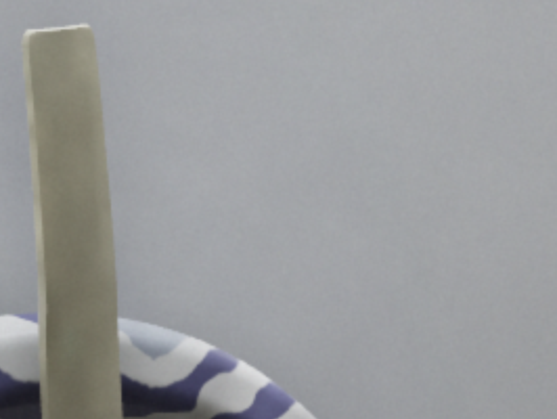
Which has the larger distance to the camera, the spoon seen at (x=76, y=401) or pixel (x=344, y=252)? Answer in a sentence.
Pixel (x=344, y=252) is deeper.

How far does the spoon seen at (x=76, y=401) sit from pixel (x=47, y=252)? Tell me briefly.
Roughly 2.2 cm.

From where this photo was taken, how far away is pixel (x=153, y=13)? Answer in a sentence.
It's roughly 18.4 cm from the lens.

Can you tell how far pixel (x=231, y=392) is from the camera? Tell me briefly.
Roughly 14.6 cm.

Tell me how much more distant pixel (x=549, y=394) is than pixel (x=47, y=252). Tell me briefly.
Around 14.2 cm, I think.

What is the direct line distance between pixel (x=344, y=252) and pixel (x=231, y=392)? Answer in a sentence.
The distance is about 7.3 cm.

From this vantage point, how far off is pixel (x=112, y=189)? Tell me briefly.
Depth: 17.6 cm.

